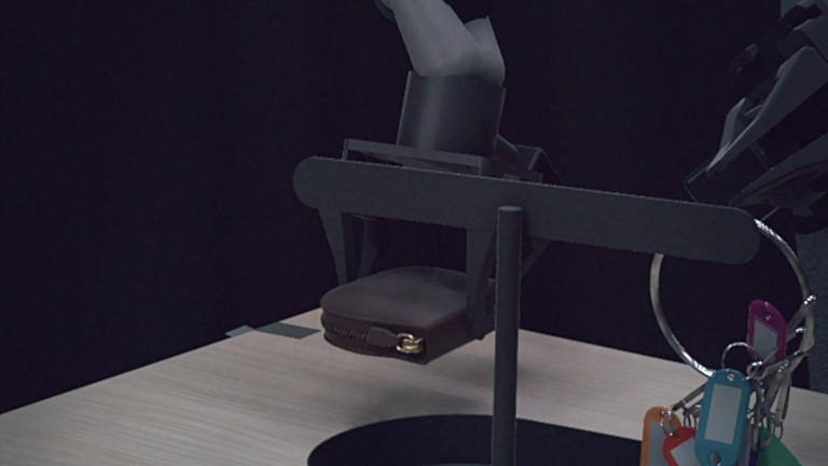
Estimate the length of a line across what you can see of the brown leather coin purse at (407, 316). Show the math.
Real span: about 8.1 cm
Opposite edges: (324, 329), (465, 308)
Apparent span = sqrt((465 - 324)^2 + (329 - 308)^2) = 143 px
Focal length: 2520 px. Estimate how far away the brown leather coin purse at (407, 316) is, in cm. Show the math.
Distance = focal length * real span / apparent span = 2520 * 8.1 / 143 = 142.7 cm
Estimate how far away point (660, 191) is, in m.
2.928
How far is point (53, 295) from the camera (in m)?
2.757
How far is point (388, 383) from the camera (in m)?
1.534
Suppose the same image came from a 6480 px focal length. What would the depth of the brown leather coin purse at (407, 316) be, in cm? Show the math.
Distance = focal length * real span / apparent span = 6480 * 8.1 / 143 = 367.0 cm
